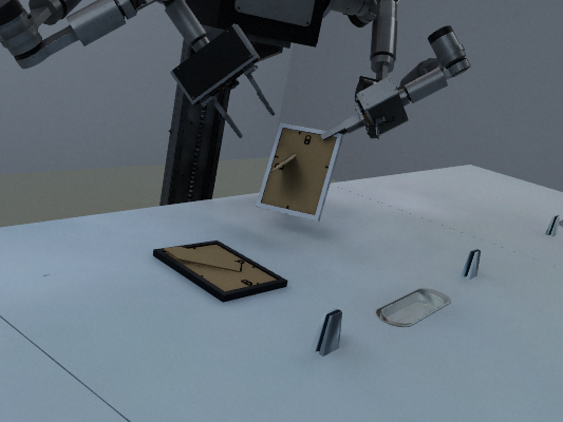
**So is the spot at (294, 233) further from the camera than 110 cm, would you say?**
yes

**delta depth the spot at (285, 210) vs the tapered grey block at (333, 318), in cm? Reply in plain English.**
The spot at (285, 210) sits 45.3 cm further back.

**Quick one: depth of the spot at (214, 347), in cm? Reply in plain English.**
Maybe 84.0 cm.

**Kindly provide the distance between the tapered grey block at (333, 318) and the spot at (123, 230). [cm] Reply in plain English.**
Approximately 51.4 cm.

**Say whether the spot at (292, 349) sits closer to the lens than the spot at (245, 251) does.**
yes

